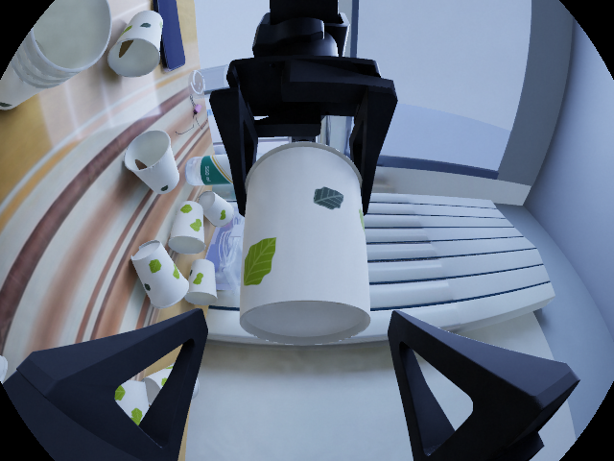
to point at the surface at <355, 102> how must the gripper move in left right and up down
right by 3.6 centimeters and up by 10.7 centimeters
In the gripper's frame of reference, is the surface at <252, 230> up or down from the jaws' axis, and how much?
up by 3.9 centimeters
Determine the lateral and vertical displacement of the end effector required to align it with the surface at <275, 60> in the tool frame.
left by 1.5 centimeters and up by 13.5 centimeters
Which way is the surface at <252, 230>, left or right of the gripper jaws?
left
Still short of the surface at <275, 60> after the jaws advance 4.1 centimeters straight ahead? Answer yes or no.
yes
